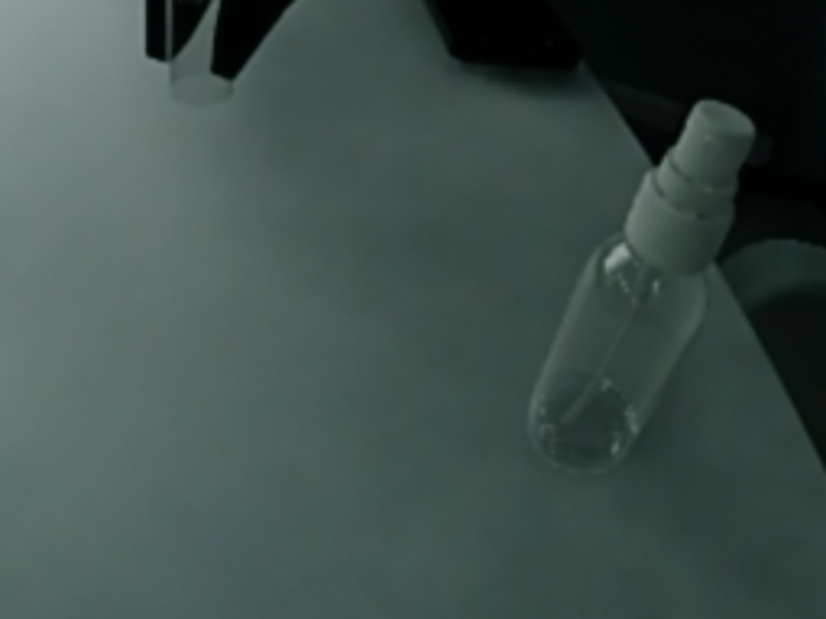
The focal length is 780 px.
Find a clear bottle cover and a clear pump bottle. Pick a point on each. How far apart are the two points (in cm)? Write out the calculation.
Clear bottle cover: pixel (183, 53), depth ≈ 23.2 cm
Clear pump bottle: pixel (623, 312), depth ≈ 17.2 cm
Gap in the image plane ≈ 15.9 cm
Depth gap = 23.2 − 17.2 = 6.0 cm
Distance = √(gap in the image plane² + depth gap²) = √(15.9² + 6.0²) = 17.0 cm
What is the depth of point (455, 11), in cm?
36.9
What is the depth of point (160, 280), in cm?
24.7
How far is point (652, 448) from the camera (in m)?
0.234
